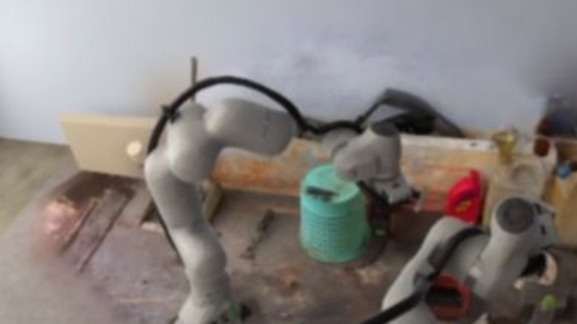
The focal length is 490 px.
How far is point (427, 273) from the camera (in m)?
0.747
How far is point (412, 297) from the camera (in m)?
0.623
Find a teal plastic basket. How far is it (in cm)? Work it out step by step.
Position in the image: (319, 227)
Opposite edges: (301, 212), (366, 212)
Span in pixels = 366 - 301 = 65 px
Real span ≈ 21.0 cm
Distance = focal length * real span / span in pixels = 490 * 21.0 / 65 = 158.3 cm
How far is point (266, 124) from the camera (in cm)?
106.9
